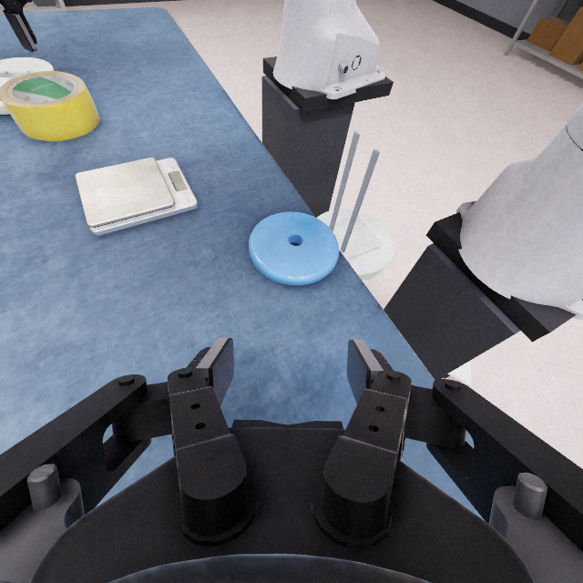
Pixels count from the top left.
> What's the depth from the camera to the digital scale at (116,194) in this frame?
about 36 cm
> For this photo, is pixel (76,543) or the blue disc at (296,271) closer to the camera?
pixel (76,543)
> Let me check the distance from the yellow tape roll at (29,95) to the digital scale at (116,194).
about 26 cm
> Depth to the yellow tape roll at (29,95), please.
about 44 cm
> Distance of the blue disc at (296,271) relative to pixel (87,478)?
about 27 cm
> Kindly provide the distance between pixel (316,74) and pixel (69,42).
about 53 cm
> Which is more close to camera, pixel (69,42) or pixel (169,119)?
pixel (169,119)
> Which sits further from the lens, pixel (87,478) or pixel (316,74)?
pixel (316,74)
